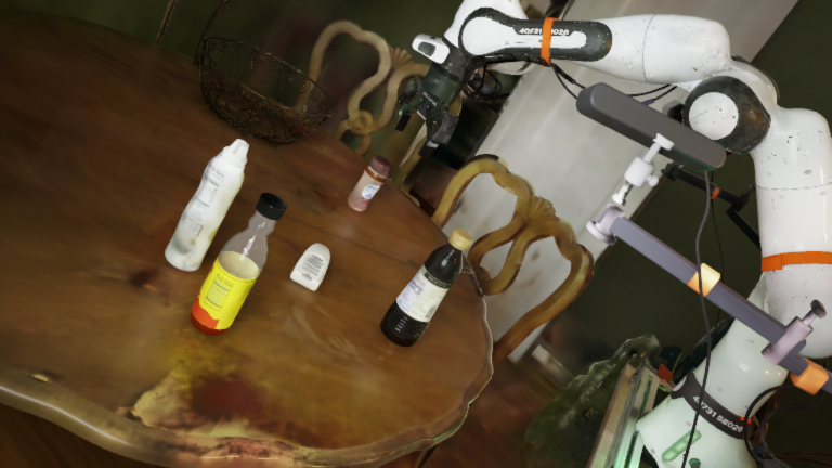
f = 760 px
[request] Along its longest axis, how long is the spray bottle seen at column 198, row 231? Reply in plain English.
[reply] It's about 0.21m long.
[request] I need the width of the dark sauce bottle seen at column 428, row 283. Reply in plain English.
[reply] About 0.06m across.
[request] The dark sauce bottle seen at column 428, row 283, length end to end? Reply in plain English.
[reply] Estimated 0.18m.
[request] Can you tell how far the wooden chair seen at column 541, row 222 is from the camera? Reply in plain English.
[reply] It's roughly 1.70m from the lens.
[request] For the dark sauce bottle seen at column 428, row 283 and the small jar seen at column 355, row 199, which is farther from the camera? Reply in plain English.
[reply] The small jar, by depth.
